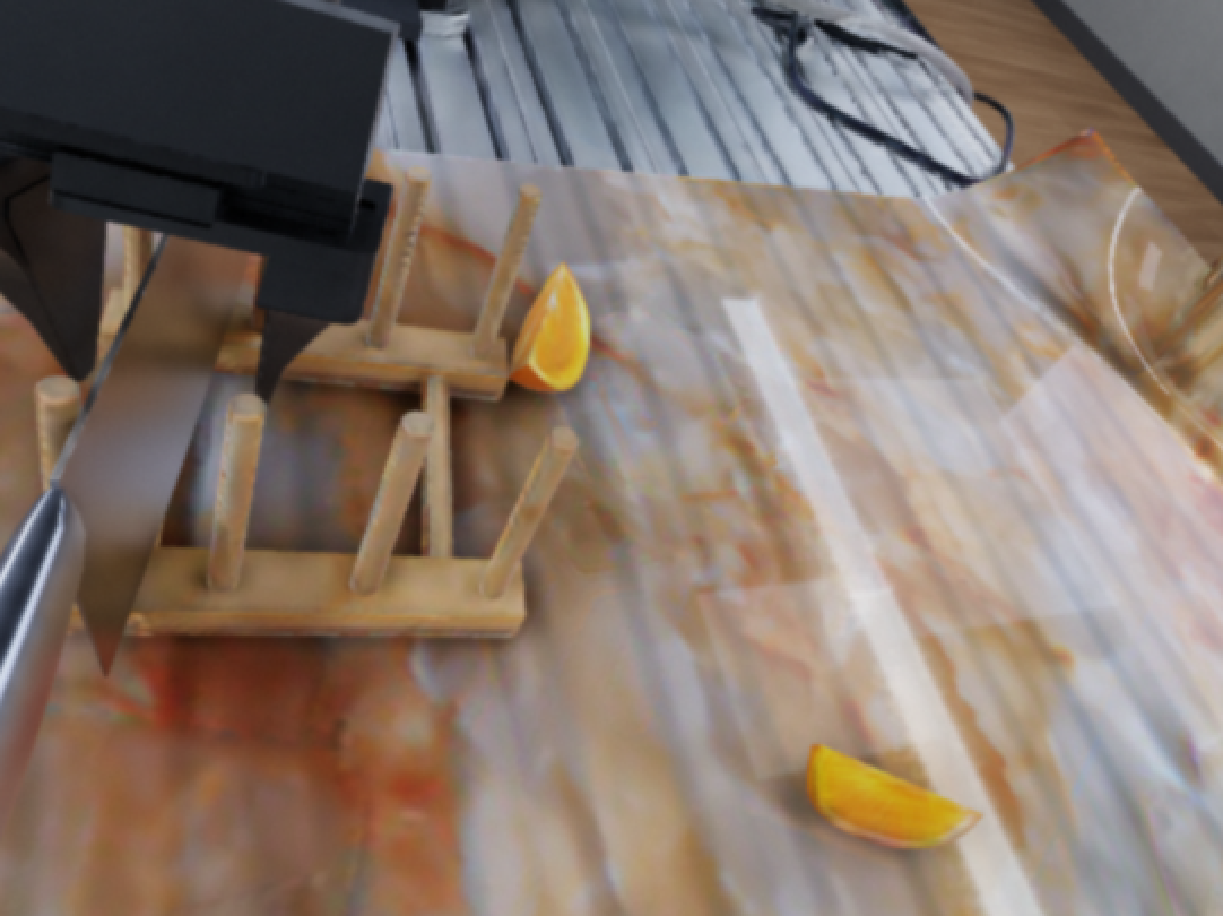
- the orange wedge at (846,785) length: 6cm
